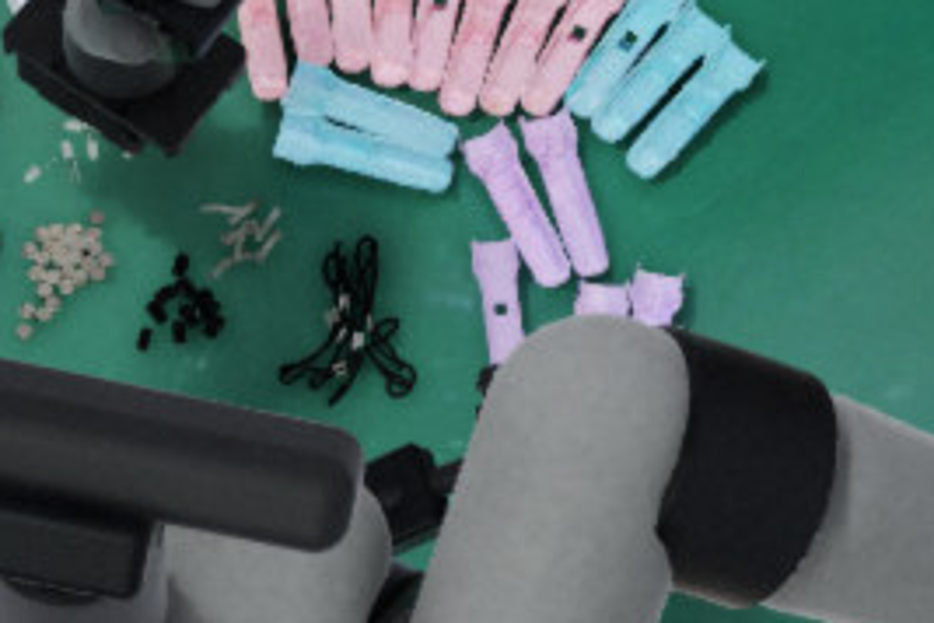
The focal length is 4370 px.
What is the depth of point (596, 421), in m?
1.473
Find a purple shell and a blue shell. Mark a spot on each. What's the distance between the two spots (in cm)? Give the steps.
Purple shell: pixel (494, 264), depth ≈ 218.1 cm
Blue shell: pixel (372, 159), depth ≈ 219.4 cm
Offset in the image plane ≈ 8.2 cm
Depth offset = 219.4 − 218.1 = 1.3 cm
Straight-line distance = √(offset in the image plane² + depth offset²) = √(8.2² + 1.3²) = 8.3 cm
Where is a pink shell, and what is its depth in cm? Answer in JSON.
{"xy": [467, 82], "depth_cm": 221.7}
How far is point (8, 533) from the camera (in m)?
1.357
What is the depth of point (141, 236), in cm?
216.9
